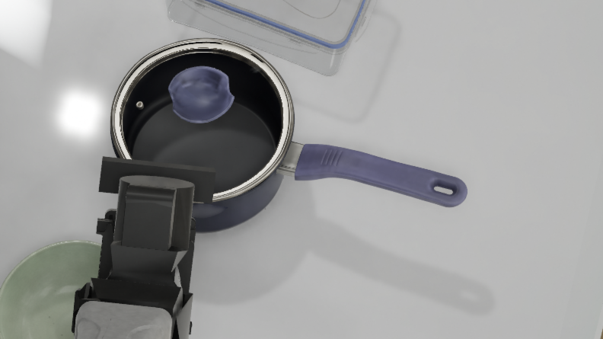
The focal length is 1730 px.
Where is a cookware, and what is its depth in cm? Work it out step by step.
Pixel: (228, 108)
Edges: (125, 75), (286, 151)
Span in pixels = sqrt((286 - 125)**2 + (151 - 75)**2) = 178 px
Physical span ~ 16.6 cm
Depth = focal length * physical span / span in pixels = 1730 * 16.6 / 178 = 161.3 cm
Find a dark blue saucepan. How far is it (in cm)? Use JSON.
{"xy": [231, 209], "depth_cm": 157.3}
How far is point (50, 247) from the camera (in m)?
1.529
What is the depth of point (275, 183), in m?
1.597
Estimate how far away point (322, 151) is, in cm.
156.3
